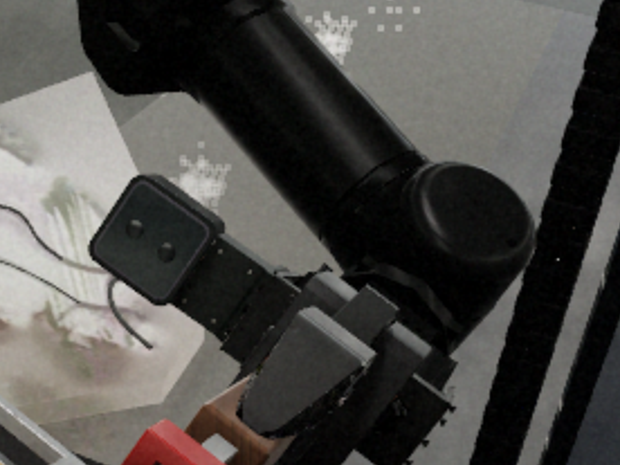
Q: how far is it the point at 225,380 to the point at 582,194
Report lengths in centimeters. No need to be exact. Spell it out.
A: One hundred twenty-three centimetres
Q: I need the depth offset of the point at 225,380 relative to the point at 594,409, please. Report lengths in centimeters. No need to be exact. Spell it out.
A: One hundred six centimetres
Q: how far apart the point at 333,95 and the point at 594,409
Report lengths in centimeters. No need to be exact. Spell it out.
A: Forty-seven centimetres
